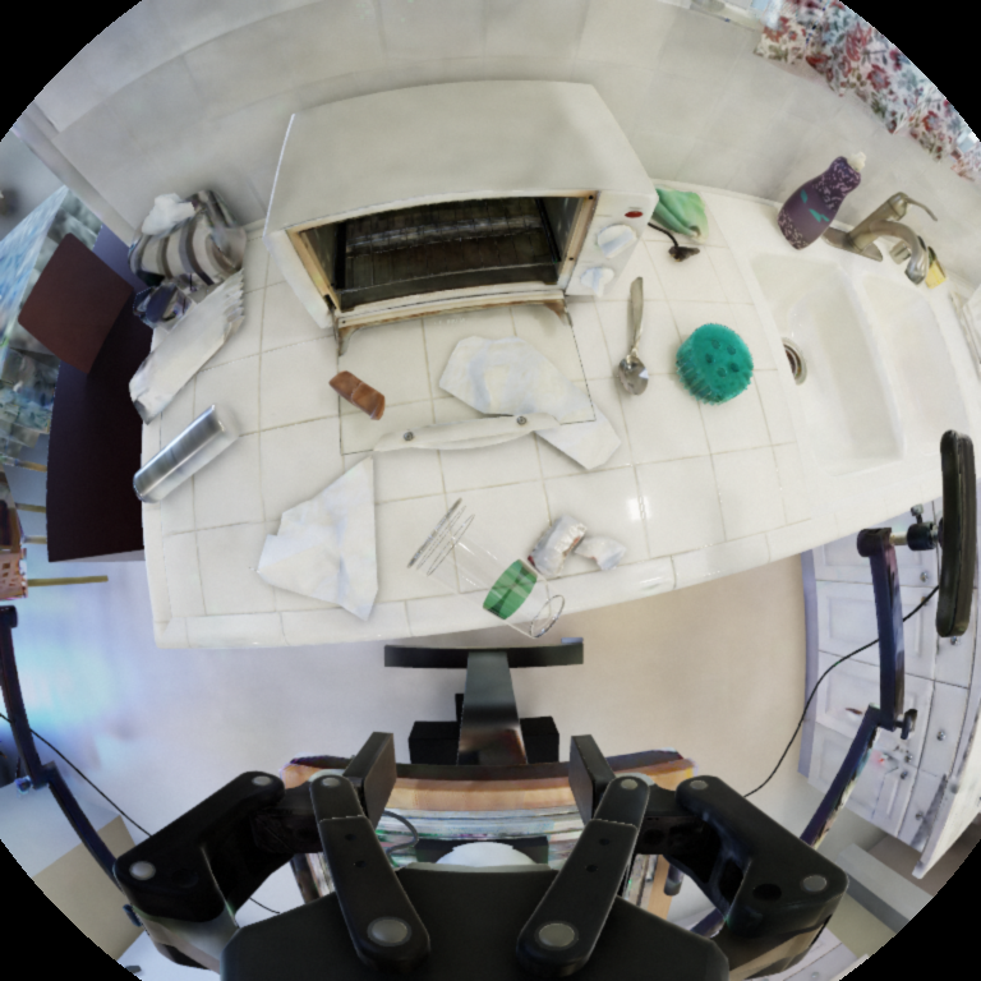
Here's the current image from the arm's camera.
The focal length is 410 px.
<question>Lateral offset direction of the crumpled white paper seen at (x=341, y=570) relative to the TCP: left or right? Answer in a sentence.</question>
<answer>Measured against the claw, the crumpled white paper seen at (x=341, y=570) lies left.</answer>
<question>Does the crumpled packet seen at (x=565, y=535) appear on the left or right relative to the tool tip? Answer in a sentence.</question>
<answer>With the gripper as reference, the crumpled packet seen at (x=565, y=535) sits to the right.</answer>
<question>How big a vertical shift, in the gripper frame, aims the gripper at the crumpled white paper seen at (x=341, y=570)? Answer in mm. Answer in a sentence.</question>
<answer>Seen from the wrist camera, the crumpled white paper seen at (x=341, y=570) sits off the gripper axis vertically, at 47 mm up.</answer>
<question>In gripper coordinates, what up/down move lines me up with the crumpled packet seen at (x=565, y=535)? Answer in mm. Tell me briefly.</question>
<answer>It's 87 mm up in the gripper's frame.</answer>
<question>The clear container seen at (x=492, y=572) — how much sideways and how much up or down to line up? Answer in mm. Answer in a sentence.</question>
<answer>To center the clear container seen at (x=492, y=572) on the tool axis, the gripper moves 5 mm to the right and 52 mm up.</answer>
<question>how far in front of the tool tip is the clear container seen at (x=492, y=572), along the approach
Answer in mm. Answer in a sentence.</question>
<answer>Moving straight along its axis, the tool tip reaches the level of the clear container seen at (x=492, y=572) after 239 mm.</answer>
